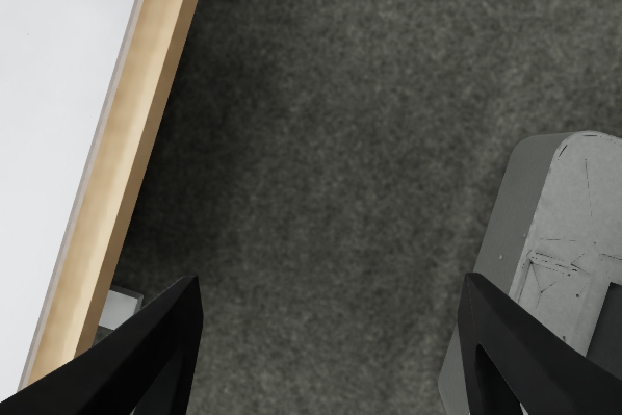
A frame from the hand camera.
the spot at (61, 355) lateral side relative to the gripper ... left
the spot at (47, 291) forward separation from fingertips along the gripper's pointing direction ... 0.144 m
remaining fingertip advance to the spot at (66, 164) ... 0.180 m
jaw tips to the spot at (61, 355) forward along the tool axis ... 0.139 m
